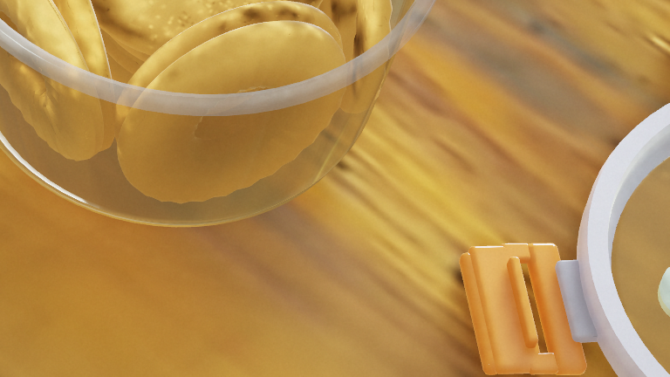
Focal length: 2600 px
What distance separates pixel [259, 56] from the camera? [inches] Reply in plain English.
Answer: The depth of pixel [259, 56] is 22.6 inches.
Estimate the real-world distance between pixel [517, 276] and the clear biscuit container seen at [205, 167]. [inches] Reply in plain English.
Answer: Between pixel [517, 276] and the clear biscuit container seen at [205, 167], the distance is 3.1 inches.
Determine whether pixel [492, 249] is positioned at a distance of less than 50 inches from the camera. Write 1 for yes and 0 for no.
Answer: 1
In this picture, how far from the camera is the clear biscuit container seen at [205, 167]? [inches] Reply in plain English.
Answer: The distance between the camera and the clear biscuit container seen at [205, 167] comes out to 22.9 inches.
